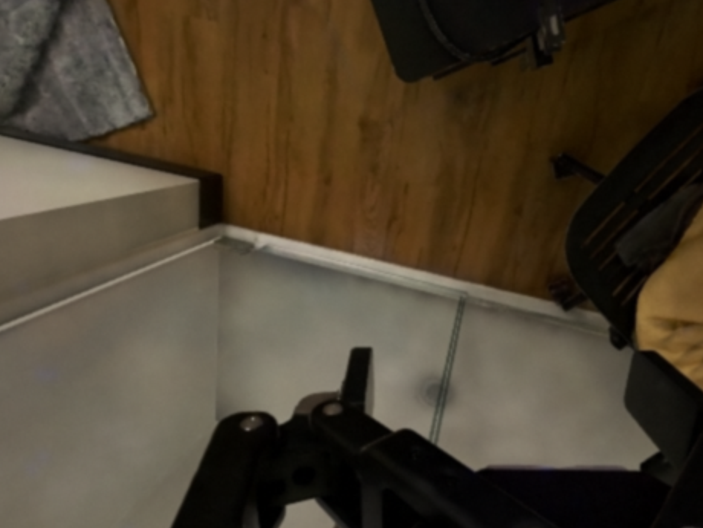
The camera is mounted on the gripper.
How far away does the bath mat at (46, 31) sit from the point where this was shot? (in m)
Answer: 1.51 m
Quick one: depth of the spot at pixel (485, 78)? (in m)
Answer: 1.22 m
Tell me the distance from the viewpoint to the spot at pixel (315, 207). (in m)
Answer: 1.43 m
How far into the scene is the spot at pixel (188, 54), counting from the camera? (in m)
Answer: 1.42 m
How far does the bath mat at (46, 31) sit from the spot at pixel (57, 159)? (in m)
Answer: 0.42 m
What's the camera's distance to the spot at pixel (447, 282)? (in m)
Answer: 1.37 m
